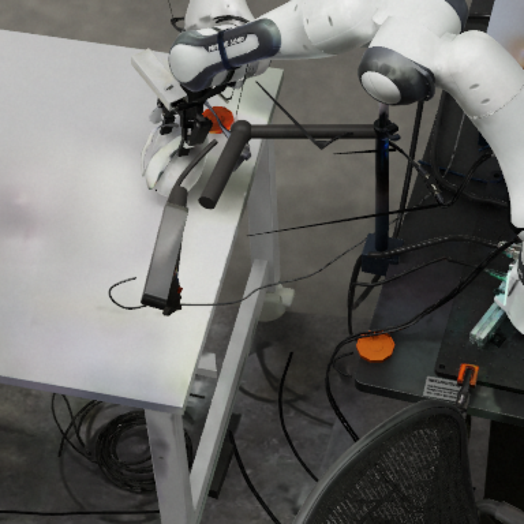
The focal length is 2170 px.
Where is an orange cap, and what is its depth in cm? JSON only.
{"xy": [384, 344], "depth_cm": 368.5}
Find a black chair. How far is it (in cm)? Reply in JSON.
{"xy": [332, 486], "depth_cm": 328.6}
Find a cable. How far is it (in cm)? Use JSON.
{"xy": [400, 251], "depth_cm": 377.9}
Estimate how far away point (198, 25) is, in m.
3.65
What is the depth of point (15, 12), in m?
5.28
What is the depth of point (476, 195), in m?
3.85
